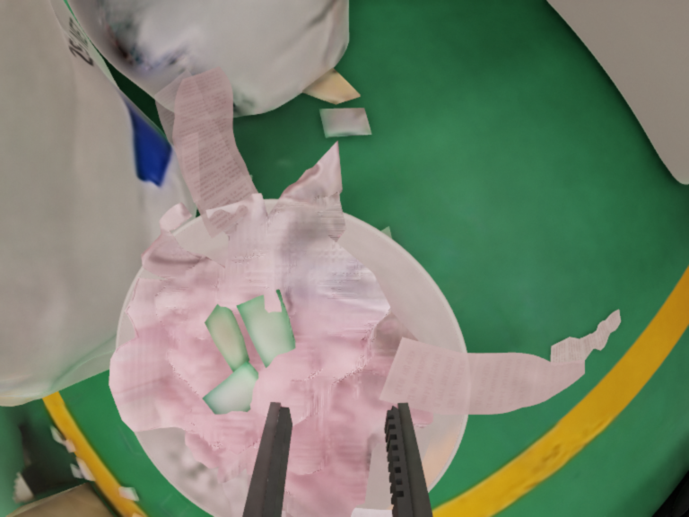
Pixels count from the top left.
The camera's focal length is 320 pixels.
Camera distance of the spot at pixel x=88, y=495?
Somewhere near 23.1 centimeters.
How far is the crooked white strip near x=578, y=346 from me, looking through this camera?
Depth: 20.5 centimeters.
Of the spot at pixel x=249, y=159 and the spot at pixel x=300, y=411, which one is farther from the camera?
The farther one is the spot at pixel x=249, y=159.
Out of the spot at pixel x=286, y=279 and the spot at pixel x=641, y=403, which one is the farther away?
The spot at pixel x=641, y=403 is the farther one.
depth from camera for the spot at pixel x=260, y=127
Its depth is about 23.3 centimeters.
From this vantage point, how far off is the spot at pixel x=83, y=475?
I'd say 24.4 centimeters.
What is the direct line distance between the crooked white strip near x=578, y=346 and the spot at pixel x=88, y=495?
54.6 centimeters
